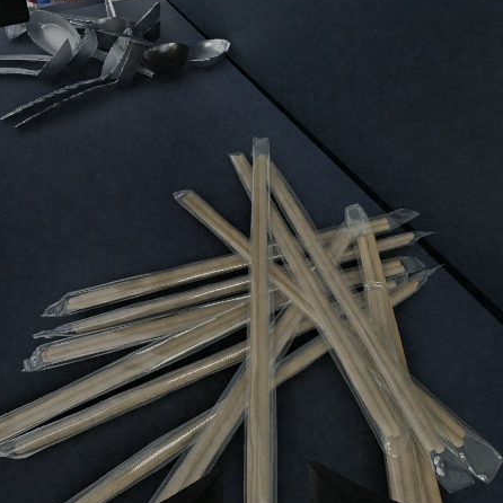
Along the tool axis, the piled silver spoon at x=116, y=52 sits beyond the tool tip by 19.3 cm.
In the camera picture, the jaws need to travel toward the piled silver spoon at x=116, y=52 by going up.
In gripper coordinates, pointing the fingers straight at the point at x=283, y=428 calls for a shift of 0.9 cm right and 1.2 cm down.
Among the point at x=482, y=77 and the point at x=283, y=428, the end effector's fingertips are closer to the point at x=283, y=428.
